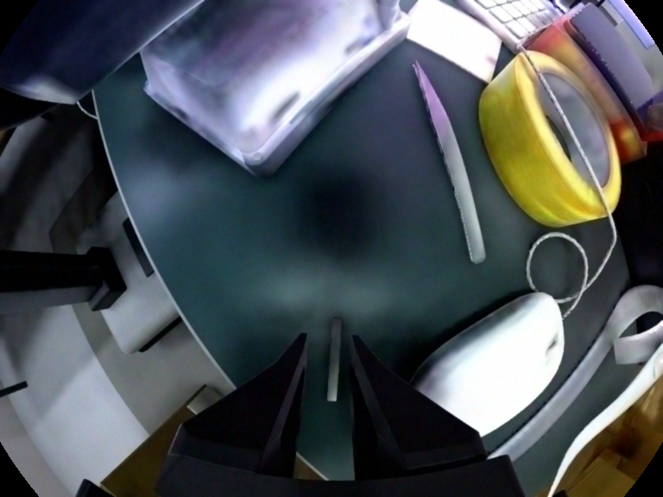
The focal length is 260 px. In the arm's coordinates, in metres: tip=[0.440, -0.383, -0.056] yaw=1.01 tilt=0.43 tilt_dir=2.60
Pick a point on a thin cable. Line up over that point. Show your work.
Thin cable: at (558, 106)
Where the gripper would land: (328, 336)
Offset right in the image ≈ 0.107 m
Offset up in the image ≈ 0.118 m
Image right, in the arm's axes = (cos(yaw), sin(yaw)) = (cos(1.01), sin(1.01)) = (0.532, 0.847)
Image up, in the arm's axes = (-sin(yaw), cos(yaw)) = (-0.847, 0.532)
Move = offset right × image right + offset up × image up = 0.107 × (0.532, 0.847) + 0.118 × (-0.847, 0.532) = (-0.043, 0.153) m
Target = tip + move = (0.440, -0.383) + (-0.043, 0.153) = (0.397, -0.230) m
Length of the move = √((-0.043)² + 0.153²) = 0.159 m
Lined up to begin with (within 0.02 m)? 0.159 ≥ 0.02, so no
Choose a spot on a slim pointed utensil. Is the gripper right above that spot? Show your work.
Slim pointed utensil: at (452, 148)
Where the gripper would land: (328, 336)
Offset right in the image ≈ 0.063 m
Offset up in the image ≈ 0.102 m
Image right, in the arm's axes = (cos(yaw), sin(yaw)) = (cos(1.01), sin(1.01)) = (0.532, 0.847)
Image up, in the arm's axes = (-sin(yaw), cos(yaw)) = (-0.847, 0.532)
Move = offset right × image right + offset up × image up = 0.063 × (0.532, 0.847) + 0.102 × (-0.847, 0.532) = (-0.053, 0.108) m
Target = tip + move = (0.440, -0.383) + (-0.053, 0.108) = (0.387, -0.275) m
Length of the move = √((-0.053)² + 0.108²) = 0.120 m
Lined up (within 0.02 m)? 0.120 ≥ 0.02, so no
